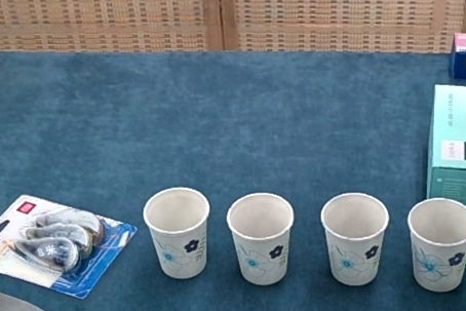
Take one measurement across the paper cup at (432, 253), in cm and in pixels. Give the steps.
Actual span ≈ 10.0 cm
Edge pixels: (423, 286), (449, 199)
Span in pixels = √((449 - 423)² + (286 - 199)²) = 91 px
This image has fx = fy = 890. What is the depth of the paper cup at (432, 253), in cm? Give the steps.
Distance = focal length · actual span / span in pixels = 890 · 10.0 / 91 = 97.8 cm
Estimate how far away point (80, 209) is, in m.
1.100
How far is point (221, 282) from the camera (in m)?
0.992
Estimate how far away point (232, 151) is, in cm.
118.6
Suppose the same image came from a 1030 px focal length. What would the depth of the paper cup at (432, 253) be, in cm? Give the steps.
Distance = focal length · actual span / span in pixels = 1030 · 10.0 / 91 = 113.2 cm
